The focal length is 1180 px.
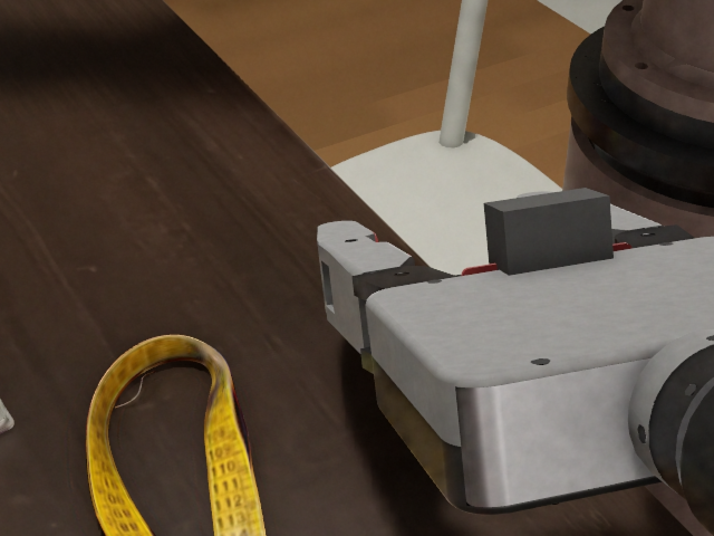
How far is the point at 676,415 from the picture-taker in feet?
0.975

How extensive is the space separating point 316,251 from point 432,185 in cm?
60.5

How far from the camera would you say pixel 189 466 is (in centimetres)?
54.4

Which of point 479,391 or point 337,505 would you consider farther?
point 337,505

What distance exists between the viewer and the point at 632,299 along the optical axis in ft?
1.208

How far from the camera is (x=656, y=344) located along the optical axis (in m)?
0.323

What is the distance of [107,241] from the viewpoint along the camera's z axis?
2.217 feet

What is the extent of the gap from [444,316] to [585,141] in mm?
268

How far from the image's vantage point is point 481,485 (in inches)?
12.62

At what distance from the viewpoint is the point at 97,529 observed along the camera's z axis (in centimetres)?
51.7

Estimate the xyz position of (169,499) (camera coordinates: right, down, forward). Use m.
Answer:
(-0.084, 0.104, 0.529)

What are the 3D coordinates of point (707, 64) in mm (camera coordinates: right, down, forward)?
(163, -95, 547)

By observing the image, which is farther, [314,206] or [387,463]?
[314,206]

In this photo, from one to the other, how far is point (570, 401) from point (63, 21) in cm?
66.7

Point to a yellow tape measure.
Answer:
[221, 426]

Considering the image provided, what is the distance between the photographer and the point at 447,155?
130.3cm

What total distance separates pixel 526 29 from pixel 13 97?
5.988 feet
